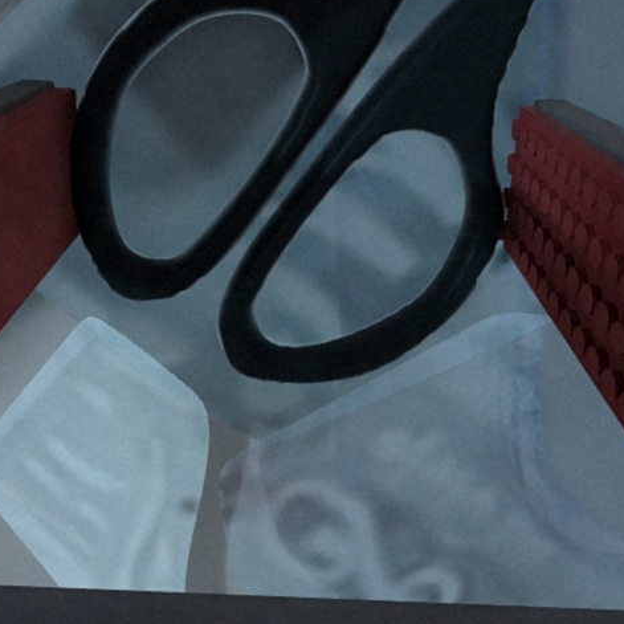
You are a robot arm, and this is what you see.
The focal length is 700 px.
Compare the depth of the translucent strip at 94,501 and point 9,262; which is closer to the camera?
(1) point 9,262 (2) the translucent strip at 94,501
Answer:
1
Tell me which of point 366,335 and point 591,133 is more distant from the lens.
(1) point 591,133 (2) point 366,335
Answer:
2
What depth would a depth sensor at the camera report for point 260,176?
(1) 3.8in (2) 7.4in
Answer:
1
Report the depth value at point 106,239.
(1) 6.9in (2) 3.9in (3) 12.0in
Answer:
2
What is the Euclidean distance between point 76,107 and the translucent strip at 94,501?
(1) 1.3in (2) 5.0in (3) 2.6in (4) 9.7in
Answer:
3
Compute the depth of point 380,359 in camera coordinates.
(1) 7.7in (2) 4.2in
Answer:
2
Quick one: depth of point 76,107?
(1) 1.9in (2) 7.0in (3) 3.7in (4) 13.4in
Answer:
3
